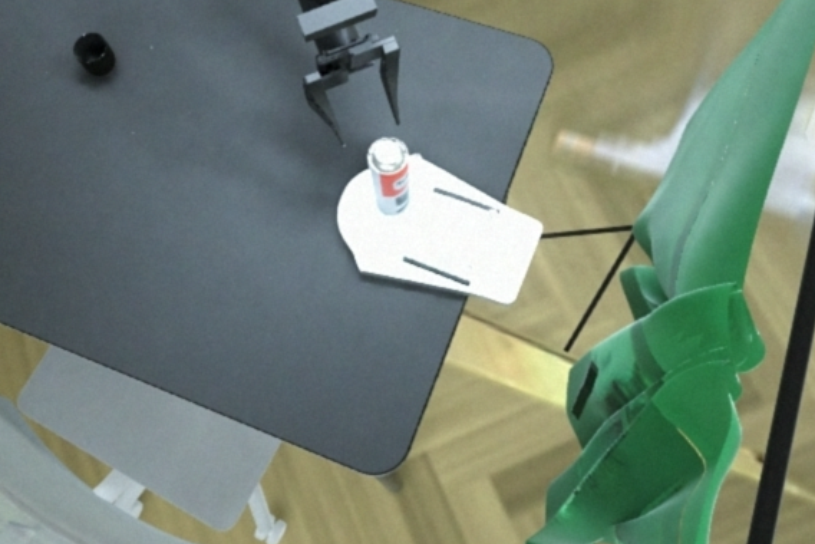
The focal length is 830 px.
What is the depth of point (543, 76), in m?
1.234
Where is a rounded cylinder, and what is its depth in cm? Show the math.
Position in the image: (92, 58)
Edge pixels: (81, 36), (108, 73)
Size in the image = √((108 − 81)² + (73 − 36)²) = 46 px
Real size ≈ 6.7 cm
Distance = focal length × real size ÷ size in the image = 830 × 6.7 ÷ 46 = 120.9 cm
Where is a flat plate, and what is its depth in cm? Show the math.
Position in the image: (469, 238)
Edge pixels: (343, 195), (526, 267)
Size in the image = √((526 − 343)² + (267 − 195)²) = 197 px
Real size ≈ 27.5 cm
Distance = focal length × real size ÷ size in the image = 830 × 27.5 ÷ 197 = 115.9 cm
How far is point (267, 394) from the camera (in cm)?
112.3
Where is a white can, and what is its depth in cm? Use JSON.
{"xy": [393, 177], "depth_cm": 103.6}
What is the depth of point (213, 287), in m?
1.178
